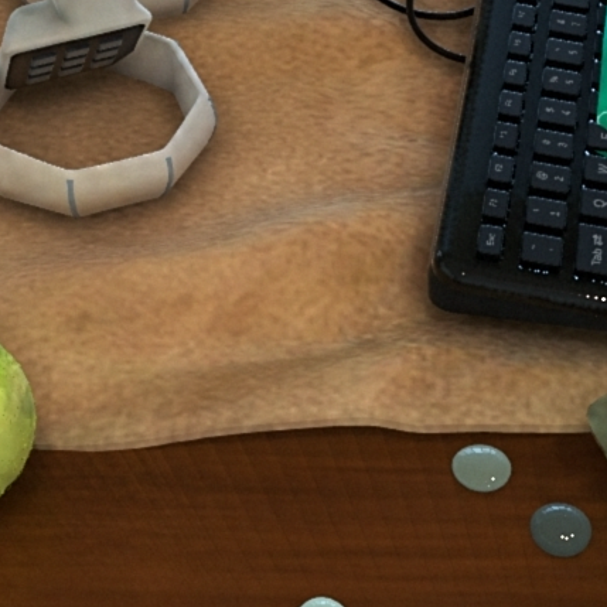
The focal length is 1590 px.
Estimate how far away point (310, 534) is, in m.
0.52
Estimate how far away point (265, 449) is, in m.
0.54
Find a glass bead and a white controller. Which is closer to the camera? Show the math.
Glass bead: at (491, 469), depth ≈ 53.3 cm
White controller: at (99, 24), depth ≈ 59.0 cm
Depths: 53.3 < 59.0
Closer: glass bead
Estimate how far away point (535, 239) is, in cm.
55.3
